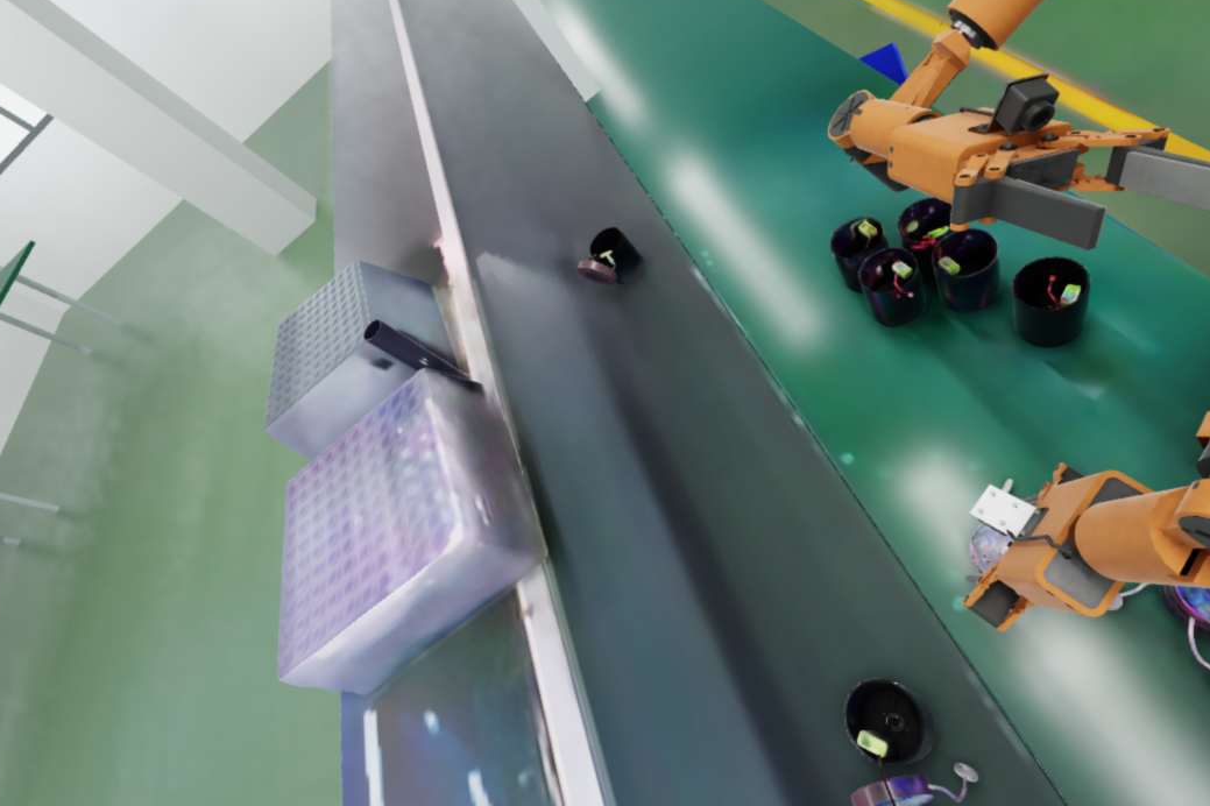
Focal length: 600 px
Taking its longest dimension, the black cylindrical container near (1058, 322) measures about 9.0 cm.
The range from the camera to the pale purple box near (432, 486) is 78.2 cm.
